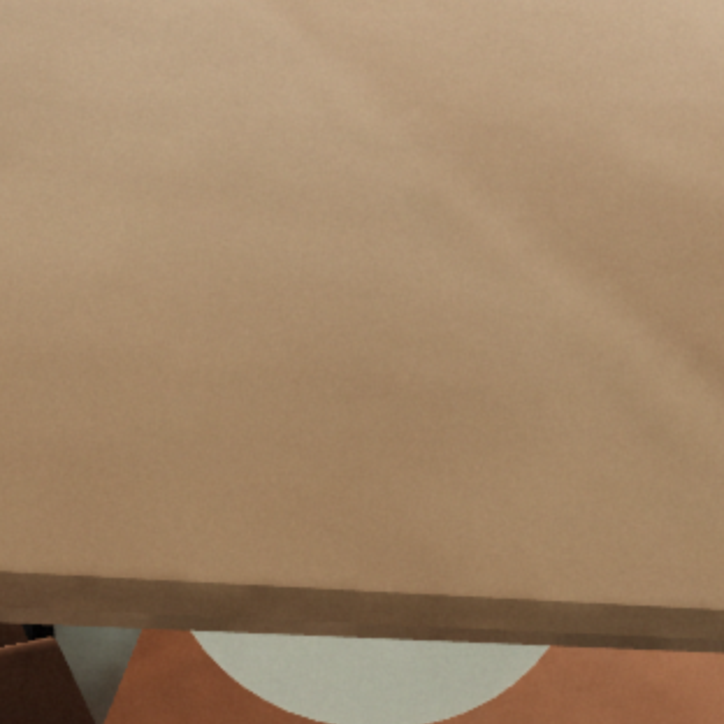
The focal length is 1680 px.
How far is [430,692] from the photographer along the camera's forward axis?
0.514 feet

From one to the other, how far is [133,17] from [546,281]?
0.126ft

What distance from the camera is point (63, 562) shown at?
0.04m

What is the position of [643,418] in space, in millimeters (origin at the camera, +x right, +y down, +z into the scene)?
(9, 2, 51)

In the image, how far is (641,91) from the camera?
8.9 cm

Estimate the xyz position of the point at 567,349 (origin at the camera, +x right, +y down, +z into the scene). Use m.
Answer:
(0.007, 0.000, 0.055)

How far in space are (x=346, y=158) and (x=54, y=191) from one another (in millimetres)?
17

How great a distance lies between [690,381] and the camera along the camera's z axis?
0.179 feet

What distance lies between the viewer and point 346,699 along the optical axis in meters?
0.16

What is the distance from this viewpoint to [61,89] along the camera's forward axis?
0.07 metres

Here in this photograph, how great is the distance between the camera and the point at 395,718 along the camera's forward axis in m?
0.16

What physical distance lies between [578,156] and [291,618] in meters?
0.05

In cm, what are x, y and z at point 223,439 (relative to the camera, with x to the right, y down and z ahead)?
(-0.3, 0.2, 4.3)

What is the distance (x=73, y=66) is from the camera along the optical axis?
7.9 cm

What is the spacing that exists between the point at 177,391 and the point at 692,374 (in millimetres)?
19

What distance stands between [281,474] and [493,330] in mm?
16

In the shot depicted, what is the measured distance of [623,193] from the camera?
7.2 centimetres
